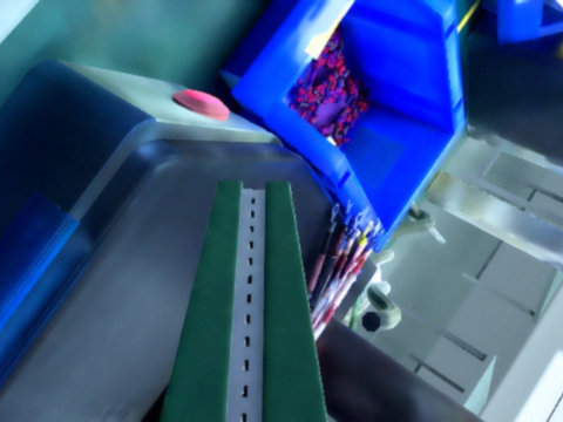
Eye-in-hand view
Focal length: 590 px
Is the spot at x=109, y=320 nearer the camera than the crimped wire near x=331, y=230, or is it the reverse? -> the spot at x=109, y=320
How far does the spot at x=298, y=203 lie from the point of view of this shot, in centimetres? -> 32.3 cm
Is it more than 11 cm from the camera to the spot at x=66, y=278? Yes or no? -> yes
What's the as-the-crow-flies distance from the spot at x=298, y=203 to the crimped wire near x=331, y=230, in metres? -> 0.045 m
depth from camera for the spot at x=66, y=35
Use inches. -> 10.0 in
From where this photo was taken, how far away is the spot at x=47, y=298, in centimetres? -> 21.1 cm
